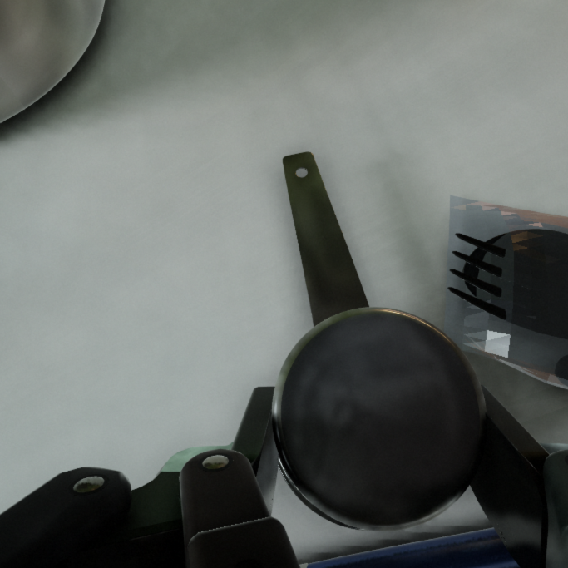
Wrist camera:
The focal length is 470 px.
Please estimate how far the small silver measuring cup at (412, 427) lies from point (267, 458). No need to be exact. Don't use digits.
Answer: three centimetres
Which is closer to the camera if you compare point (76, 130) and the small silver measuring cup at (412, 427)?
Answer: the small silver measuring cup at (412, 427)
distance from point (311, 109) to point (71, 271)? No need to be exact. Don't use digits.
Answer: eleven centimetres
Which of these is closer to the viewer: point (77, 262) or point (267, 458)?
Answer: point (267, 458)
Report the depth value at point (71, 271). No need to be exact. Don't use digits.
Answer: seventeen centimetres
